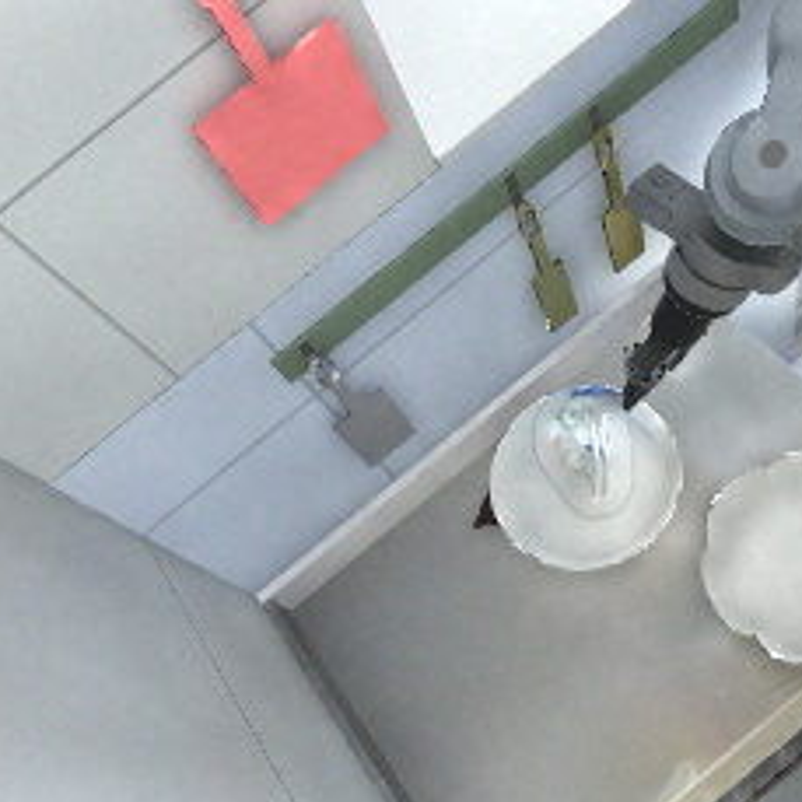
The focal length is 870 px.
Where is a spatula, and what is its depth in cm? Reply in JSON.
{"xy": [278, 141], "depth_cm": 55.9}
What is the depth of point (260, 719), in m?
0.696
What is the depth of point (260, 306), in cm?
66.4
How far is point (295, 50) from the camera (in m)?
0.525
